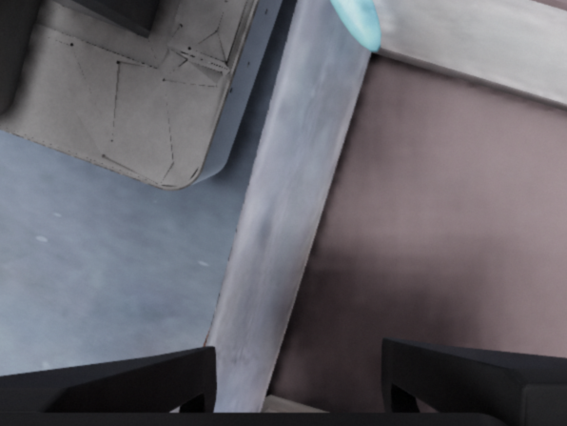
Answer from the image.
(1) What distance is the surface at column 556, row 119 from the camera at?
Solution: Roughly 6.6 inches from the viewpoint.
(2) Find the distance between the surface at column 91, row 92 and the camera.
Solution: It's roughly 26.4 inches from the lens.
(3) Compute the depth of the surface at column 179, row 33 in camera coordinates.
Solution: Close to 25.5 inches.
